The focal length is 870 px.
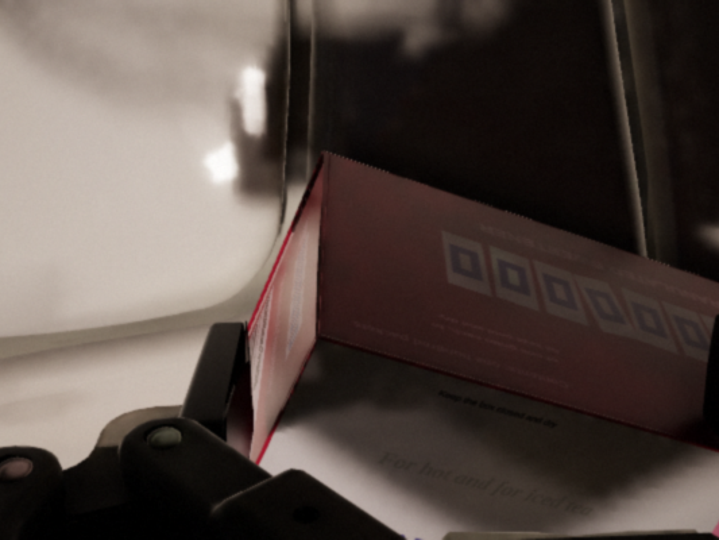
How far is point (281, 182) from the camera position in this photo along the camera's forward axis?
0.212 metres

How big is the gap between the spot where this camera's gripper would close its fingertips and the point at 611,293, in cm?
3.8

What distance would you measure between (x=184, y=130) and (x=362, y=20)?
49 mm

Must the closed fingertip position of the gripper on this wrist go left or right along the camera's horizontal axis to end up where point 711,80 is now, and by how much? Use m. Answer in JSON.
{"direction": "right", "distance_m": 0.060}

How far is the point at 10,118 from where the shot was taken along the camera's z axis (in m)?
0.206

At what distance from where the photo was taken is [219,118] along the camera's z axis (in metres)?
0.205

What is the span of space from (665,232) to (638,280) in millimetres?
28

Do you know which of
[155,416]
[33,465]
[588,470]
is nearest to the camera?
[33,465]

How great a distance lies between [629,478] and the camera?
162mm

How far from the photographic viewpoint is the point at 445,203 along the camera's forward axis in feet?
0.642

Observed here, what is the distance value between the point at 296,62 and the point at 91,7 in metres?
0.048

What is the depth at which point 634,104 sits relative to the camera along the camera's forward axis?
237 mm

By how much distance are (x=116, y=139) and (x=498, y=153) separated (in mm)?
91

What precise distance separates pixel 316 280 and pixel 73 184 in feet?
0.292

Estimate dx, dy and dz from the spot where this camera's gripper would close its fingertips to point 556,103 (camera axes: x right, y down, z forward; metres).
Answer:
(0.023, -0.052, 0.029)

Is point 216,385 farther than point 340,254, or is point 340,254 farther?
point 340,254

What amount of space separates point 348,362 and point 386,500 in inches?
1.36

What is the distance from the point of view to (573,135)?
0.672 feet

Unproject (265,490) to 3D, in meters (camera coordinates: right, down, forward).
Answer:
(-0.010, 0.024, 0.095)

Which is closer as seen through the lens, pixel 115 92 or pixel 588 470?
pixel 588 470

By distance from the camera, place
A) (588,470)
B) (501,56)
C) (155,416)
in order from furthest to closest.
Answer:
(501,56)
(588,470)
(155,416)

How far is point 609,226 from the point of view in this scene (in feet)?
0.698

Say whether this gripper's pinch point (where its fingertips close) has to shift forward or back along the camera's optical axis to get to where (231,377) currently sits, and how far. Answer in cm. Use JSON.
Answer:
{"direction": "back", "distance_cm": 3.8}

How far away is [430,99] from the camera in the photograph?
0.664ft

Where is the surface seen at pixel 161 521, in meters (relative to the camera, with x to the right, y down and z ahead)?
(-0.026, 0.032, 0.112)

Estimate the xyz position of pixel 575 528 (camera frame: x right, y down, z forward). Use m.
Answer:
(0.042, 0.050, 0.169)

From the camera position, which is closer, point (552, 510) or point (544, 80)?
point (552, 510)
